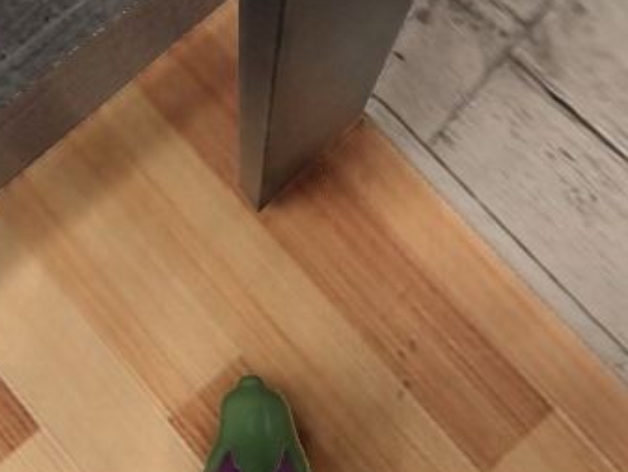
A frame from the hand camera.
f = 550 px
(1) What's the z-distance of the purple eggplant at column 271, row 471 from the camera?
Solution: ~144 mm
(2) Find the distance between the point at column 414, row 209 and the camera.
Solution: ~181 mm
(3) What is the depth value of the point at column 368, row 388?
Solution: ~166 mm
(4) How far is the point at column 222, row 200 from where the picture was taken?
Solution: ~175 mm
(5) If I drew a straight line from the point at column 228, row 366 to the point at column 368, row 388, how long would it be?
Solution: ~43 mm
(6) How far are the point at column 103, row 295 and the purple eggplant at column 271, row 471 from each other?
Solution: ~73 mm
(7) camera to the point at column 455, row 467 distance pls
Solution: ~164 mm
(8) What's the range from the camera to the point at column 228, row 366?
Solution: ~163 mm
